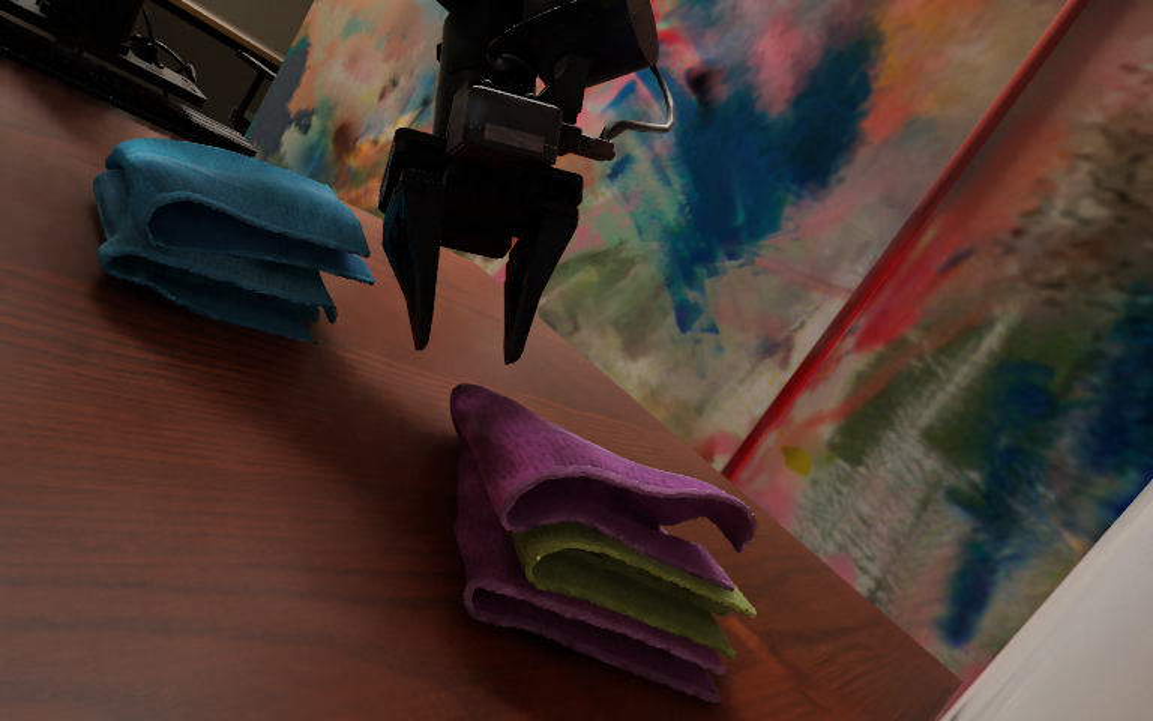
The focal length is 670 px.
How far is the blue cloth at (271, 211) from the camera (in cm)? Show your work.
Physical span ≈ 12.1 cm
Edge pixels: (126, 187), (363, 227)
Span in the image = √((363 - 126)² + (227 - 187)²) = 240 px
Depth = focal length · physical span / span in the image = 670 · 12.1 / 240 = 33.8 cm
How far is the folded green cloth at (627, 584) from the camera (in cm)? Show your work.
Physical span ≈ 2.7 cm
Edge pixels: (618, 612), (639, 554)
Span in the image = √((639 - 618)² + (612 - 554)²) = 62 px
Depth = focal length · physical span / span in the image = 670 · 2.7 / 62 = 29.2 cm
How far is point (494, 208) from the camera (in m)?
0.35
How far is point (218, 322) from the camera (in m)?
0.35
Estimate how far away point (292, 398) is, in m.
0.32
